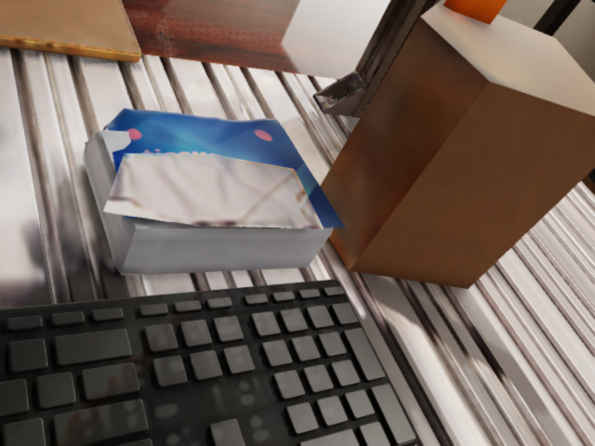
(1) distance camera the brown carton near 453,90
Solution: I'd estimate 0.310 m.
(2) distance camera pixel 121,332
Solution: I'd estimate 0.276 m.
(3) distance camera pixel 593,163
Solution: I'd estimate 0.358 m.
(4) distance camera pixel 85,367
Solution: I'd estimate 0.260 m.
